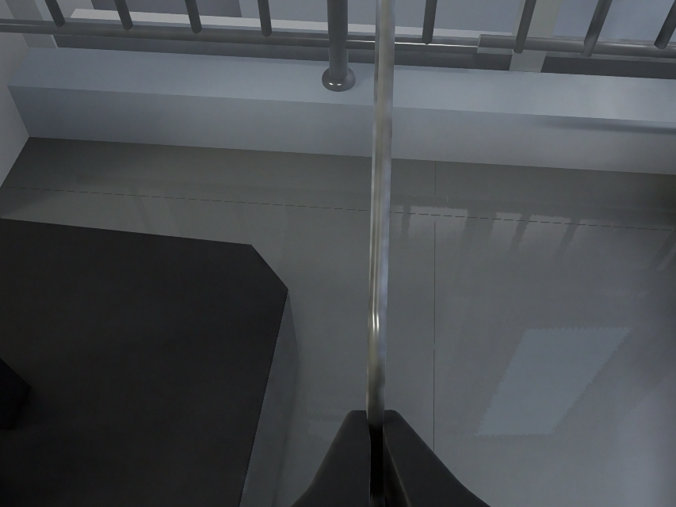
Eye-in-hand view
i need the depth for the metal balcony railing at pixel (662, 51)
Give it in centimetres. approximately 103.7 cm
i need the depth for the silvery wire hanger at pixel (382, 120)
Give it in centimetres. approximately 10.1 cm
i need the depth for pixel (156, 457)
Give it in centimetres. approximately 63.3 cm
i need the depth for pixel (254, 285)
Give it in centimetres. approximately 75.7 cm
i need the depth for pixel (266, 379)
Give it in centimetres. approximately 68.3 cm
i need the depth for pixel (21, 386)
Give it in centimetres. approximately 66.2 cm
